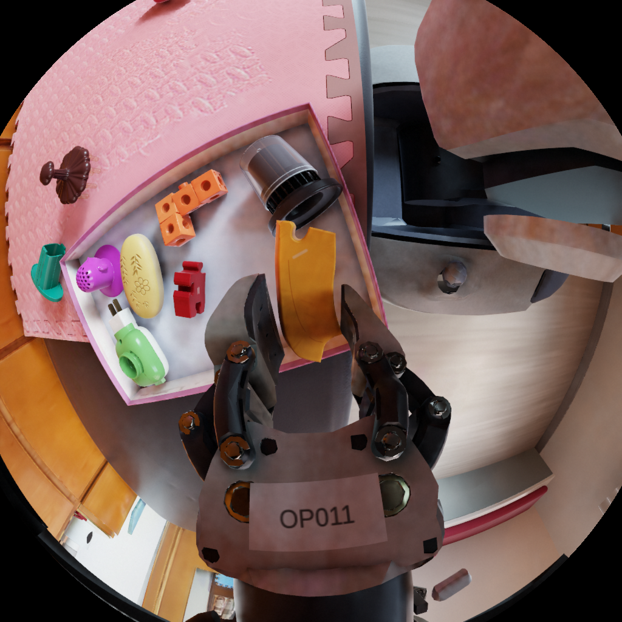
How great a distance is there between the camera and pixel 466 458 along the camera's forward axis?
1126mm

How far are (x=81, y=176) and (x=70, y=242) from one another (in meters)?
0.097

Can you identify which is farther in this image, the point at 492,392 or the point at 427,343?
the point at 492,392

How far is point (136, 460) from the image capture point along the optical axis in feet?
1.170

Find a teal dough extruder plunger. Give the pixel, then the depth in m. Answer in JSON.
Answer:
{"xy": [49, 263], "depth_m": 0.169}

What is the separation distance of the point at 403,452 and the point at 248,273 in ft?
0.591

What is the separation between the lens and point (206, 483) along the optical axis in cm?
5.5

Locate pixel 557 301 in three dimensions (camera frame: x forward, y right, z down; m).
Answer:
(0.773, 1.209, -0.046)

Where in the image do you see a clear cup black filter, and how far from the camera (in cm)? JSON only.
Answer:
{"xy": [300, 191], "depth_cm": 13.0}

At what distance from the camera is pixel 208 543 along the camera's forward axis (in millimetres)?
42

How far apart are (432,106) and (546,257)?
0.123 meters

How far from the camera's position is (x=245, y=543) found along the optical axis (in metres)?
0.043

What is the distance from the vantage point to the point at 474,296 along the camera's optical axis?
394 mm

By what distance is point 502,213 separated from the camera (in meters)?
0.472

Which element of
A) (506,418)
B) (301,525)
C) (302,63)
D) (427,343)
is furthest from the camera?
(506,418)

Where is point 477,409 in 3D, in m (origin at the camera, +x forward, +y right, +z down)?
(0.974, 0.842, 0.495)

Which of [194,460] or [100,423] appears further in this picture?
[100,423]

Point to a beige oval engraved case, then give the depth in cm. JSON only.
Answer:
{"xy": [138, 250], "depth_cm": 17.1}

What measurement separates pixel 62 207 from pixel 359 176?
0.352 m

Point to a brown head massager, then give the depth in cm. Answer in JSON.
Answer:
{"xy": [70, 185], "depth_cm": 14.1}

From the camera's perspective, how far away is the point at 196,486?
369mm
